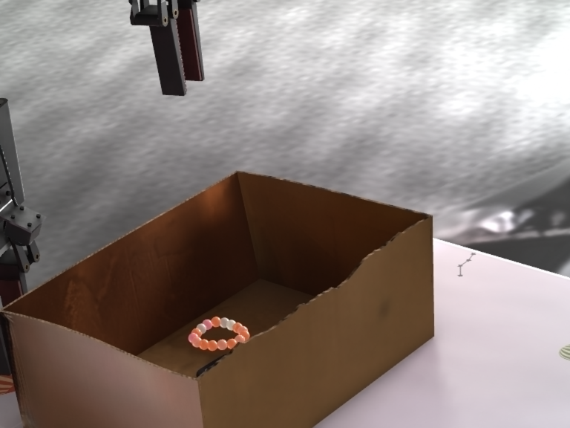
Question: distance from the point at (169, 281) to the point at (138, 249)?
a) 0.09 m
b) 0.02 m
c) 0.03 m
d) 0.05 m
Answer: d) 0.05 m

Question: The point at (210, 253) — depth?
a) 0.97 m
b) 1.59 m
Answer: b) 1.59 m

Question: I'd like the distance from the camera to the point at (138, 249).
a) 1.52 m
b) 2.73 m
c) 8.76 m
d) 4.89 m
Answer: a) 1.52 m

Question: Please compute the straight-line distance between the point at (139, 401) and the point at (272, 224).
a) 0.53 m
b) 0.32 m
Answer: b) 0.32 m

